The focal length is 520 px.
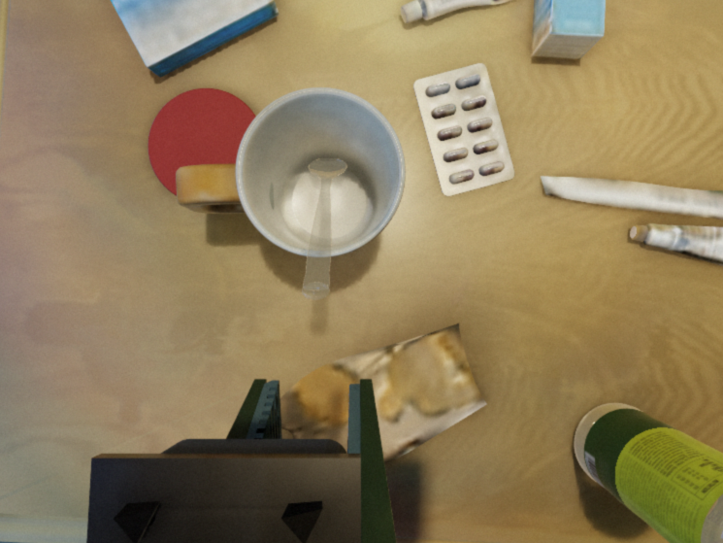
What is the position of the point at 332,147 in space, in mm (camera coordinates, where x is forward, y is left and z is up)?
(373, 21, 89)

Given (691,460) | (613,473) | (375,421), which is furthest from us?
(613,473)

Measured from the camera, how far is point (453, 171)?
0.40 meters

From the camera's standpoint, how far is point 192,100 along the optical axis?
0.39m

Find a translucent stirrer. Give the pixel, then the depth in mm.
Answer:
(322, 218), 300 mm

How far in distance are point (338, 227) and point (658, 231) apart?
238 mm

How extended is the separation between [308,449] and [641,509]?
0.32 meters

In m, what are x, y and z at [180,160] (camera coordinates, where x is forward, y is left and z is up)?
(0.394, 0.137, 0.084)

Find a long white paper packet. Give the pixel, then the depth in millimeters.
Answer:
[576,188], 400 millimeters

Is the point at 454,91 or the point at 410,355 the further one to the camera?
the point at 454,91

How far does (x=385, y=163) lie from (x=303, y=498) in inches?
11.13

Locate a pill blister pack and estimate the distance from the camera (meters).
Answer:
(467, 141), 0.402 meters

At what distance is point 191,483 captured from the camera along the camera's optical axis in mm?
52

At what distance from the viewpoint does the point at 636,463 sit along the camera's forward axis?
32.0 cm

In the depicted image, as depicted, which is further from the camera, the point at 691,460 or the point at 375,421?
the point at 691,460

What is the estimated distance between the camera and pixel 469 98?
1.320ft

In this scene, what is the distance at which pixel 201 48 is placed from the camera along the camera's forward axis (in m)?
0.39

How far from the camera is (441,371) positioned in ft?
1.25

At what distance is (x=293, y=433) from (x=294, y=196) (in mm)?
172

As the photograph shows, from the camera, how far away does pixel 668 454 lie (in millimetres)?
306

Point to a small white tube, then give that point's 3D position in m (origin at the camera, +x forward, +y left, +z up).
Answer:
(698, 243), at (0.397, -0.254, 0.021)
